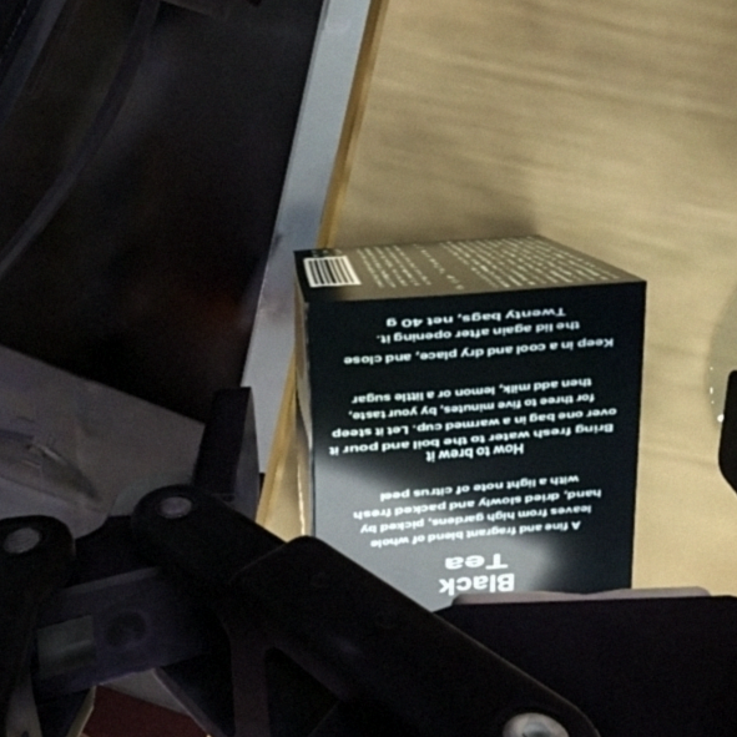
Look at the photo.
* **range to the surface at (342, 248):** 21.8 centimetres
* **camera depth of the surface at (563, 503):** 17.9 centimetres
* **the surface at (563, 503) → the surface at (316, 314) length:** 6.6 centimetres
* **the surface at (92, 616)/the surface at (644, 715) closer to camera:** the surface at (644, 715)
